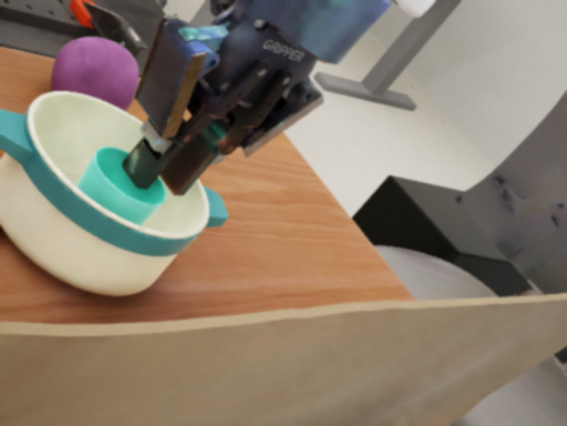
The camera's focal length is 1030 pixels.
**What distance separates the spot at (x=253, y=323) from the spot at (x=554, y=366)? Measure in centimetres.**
147.6cm

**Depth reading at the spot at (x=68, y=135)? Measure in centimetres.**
66.1cm

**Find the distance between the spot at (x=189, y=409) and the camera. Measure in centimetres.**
42.3cm

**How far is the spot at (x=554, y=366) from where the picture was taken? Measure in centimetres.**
174.7cm

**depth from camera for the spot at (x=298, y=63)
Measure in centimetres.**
59.1cm

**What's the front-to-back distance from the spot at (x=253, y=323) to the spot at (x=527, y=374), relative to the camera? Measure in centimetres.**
123.6cm

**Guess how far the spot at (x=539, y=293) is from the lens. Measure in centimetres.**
177.8cm

